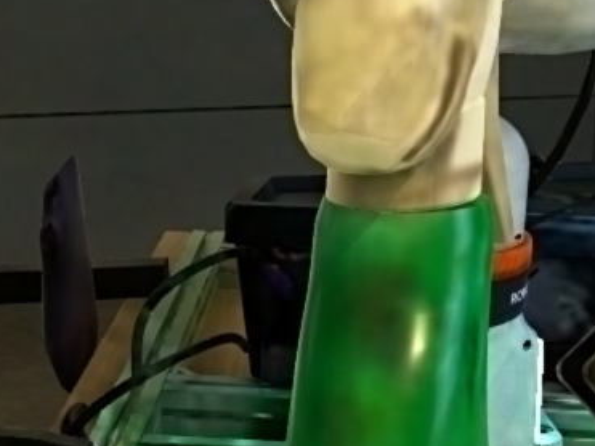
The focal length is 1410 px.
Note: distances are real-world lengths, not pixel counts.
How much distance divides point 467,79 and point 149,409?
33.33 inches

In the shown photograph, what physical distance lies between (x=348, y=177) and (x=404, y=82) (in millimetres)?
34

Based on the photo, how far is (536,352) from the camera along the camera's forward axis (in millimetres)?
966

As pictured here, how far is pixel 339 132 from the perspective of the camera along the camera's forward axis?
0.846 ft

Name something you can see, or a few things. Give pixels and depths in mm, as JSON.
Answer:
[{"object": "green spray bottle", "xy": [401, 408], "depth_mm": 273}]

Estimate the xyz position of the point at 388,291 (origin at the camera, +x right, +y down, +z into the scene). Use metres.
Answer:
(0.018, 0.014, 0.282)

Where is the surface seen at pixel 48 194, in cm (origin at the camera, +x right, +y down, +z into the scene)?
(-22.0, -2.5, 125.8)

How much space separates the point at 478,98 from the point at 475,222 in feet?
0.083

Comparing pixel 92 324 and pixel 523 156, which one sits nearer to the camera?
pixel 523 156

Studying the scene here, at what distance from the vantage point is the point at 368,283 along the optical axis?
0.284 meters

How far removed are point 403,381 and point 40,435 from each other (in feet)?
2.383

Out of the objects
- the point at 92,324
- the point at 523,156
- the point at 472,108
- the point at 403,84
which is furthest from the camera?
the point at 92,324

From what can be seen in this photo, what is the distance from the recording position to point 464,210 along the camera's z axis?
288 mm

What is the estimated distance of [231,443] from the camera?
103.5 cm

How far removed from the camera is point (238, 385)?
1155 millimetres

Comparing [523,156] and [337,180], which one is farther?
[523,156]

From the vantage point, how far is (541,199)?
1.229m

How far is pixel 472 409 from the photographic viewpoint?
11.22 inches
